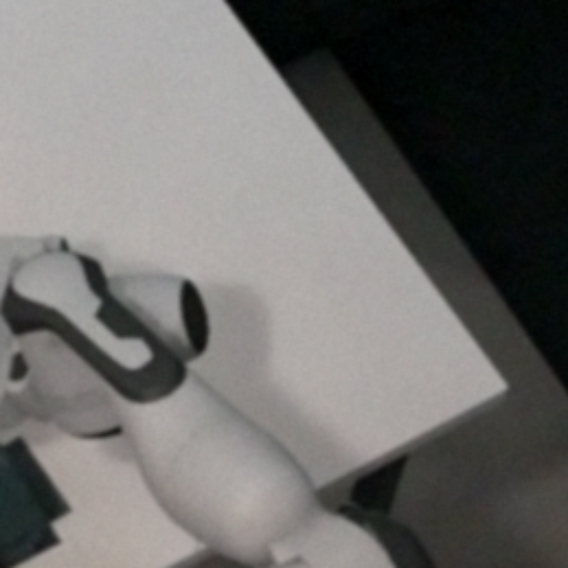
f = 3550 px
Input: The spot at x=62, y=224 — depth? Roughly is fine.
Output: 12 ft
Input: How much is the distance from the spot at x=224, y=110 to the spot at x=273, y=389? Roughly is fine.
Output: 1 ft
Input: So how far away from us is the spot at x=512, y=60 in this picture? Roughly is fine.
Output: 16 ft
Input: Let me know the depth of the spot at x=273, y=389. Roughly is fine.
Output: 12 ft
